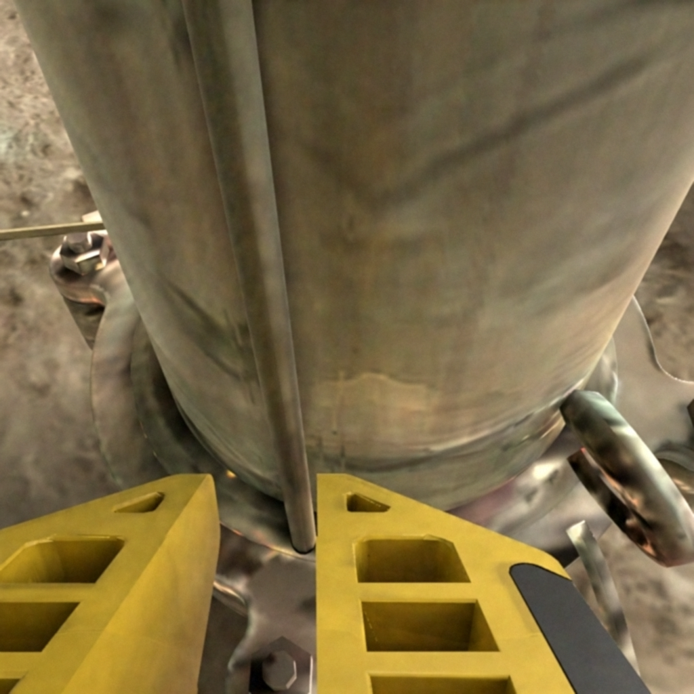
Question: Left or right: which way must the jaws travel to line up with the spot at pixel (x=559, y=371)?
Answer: It's right for the spot at pixel (x=559, y=371).

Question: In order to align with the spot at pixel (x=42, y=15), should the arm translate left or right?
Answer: The spot at pixel (x=42, y=15)? left.

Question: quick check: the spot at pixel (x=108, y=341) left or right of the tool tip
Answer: Left, no doubt.

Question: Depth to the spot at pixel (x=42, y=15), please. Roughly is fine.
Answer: Roughly 0.07 m from the viewpoint.

